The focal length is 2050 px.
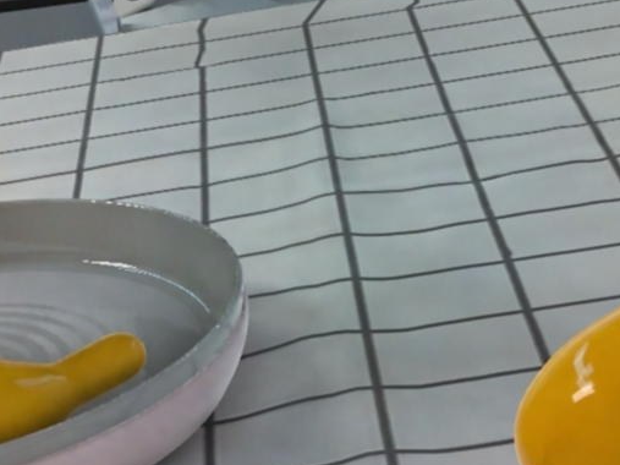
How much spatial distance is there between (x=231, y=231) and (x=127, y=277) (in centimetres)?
6.4

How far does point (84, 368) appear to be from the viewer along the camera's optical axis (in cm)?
52.4

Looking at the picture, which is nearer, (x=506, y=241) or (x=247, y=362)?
(x=247, y=362)

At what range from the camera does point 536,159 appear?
2.362 feet

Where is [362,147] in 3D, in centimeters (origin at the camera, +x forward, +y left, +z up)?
(75.9, -1.9, 3.1)

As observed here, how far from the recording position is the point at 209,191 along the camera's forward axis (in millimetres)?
742

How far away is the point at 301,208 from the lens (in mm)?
705

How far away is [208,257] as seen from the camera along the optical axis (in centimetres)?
61.7

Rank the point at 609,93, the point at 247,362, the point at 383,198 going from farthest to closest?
the point at 609,93 > the point at 383,198 > the point at 247,362

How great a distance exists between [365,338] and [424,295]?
1.33 inches

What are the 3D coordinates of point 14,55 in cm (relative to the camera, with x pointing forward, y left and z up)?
(95.9, 13.7, 8.2)

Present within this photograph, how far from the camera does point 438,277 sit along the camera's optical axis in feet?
2.076

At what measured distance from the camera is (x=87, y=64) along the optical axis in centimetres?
92.6

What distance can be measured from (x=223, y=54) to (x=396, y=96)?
121 millimetres

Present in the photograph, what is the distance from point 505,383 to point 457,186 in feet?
0.526

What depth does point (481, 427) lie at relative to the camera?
0.536m

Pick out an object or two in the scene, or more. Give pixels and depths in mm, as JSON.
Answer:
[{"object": "pink plate", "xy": [159, 435], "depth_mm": 532}]

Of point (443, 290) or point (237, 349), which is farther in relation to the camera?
point (443, 290)
